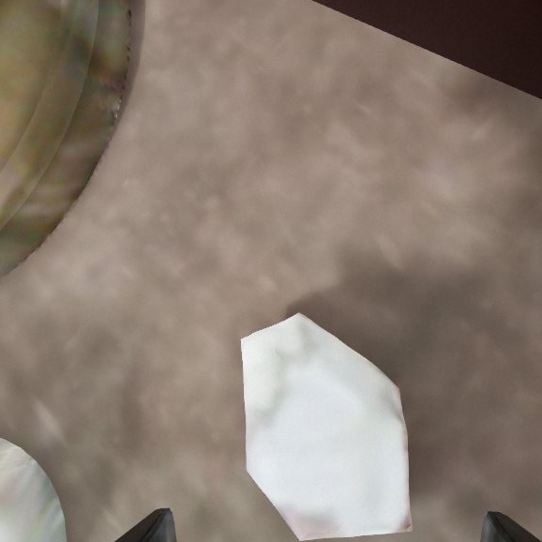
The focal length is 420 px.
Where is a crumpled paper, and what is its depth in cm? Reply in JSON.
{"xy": [308, 443], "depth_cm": 10.3}
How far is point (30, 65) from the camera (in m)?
0.133
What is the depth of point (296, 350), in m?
0.110
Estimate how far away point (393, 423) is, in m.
0.101
